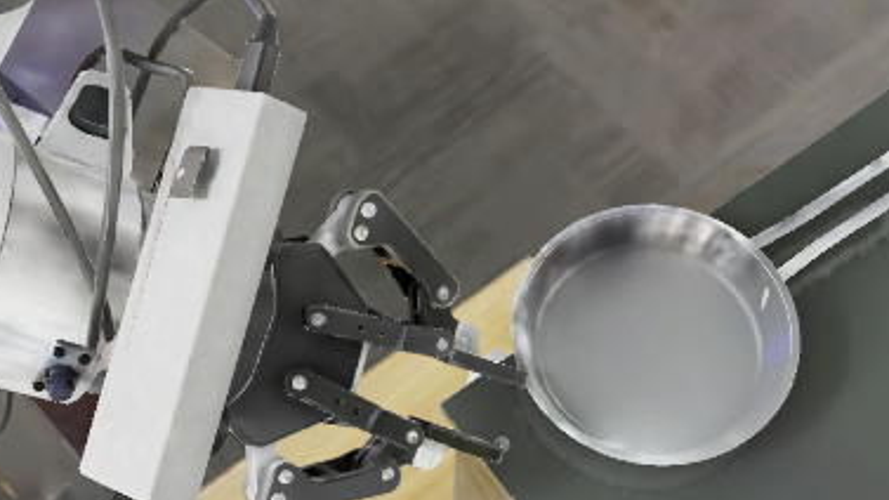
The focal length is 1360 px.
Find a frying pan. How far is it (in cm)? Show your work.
Location: (644, 371)
Opposite edges: (713, 219), (758, 431)
Span in pixels = sqrt((758 - 713)^2 + (431 - 219)^2) = 217 px
Actual span ≈ 10.1 cm
Distance = focal length * actual span / span in pixels = 1360 * 10.1 / 217 = 63.3 cm
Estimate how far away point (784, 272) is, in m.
0.610
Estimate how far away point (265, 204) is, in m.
0.423
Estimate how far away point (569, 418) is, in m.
0.619
